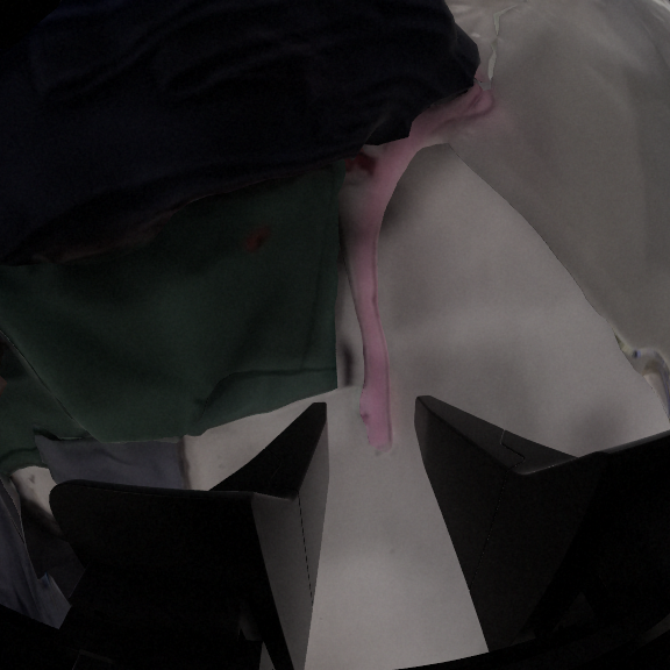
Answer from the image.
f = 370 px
Question: pointing line of jaws within 40 mm of the pink fabric strip near (371, 193)
A) No
B) Yes
Answer: A

Question: pointing line of jaws within 20 mm of the spot at (208, 330)
A) No
B) Yes
Answer: A

Question: pointing line of jaws within 35 mm of the spot at (116, 362)
A) Yes
B) No
Answer: B

Question: Exercise: find the lateral displacement from the fingertips to the spot at (14, 389).
A) 147 mm to the right
B) 147 mm to the left
Answer: B

Question: How far must you still advance to be level with the pink fabric strip near (371, 193)?
A) 125 mm
B) 75 mm
C) 45 mm
Answer: C

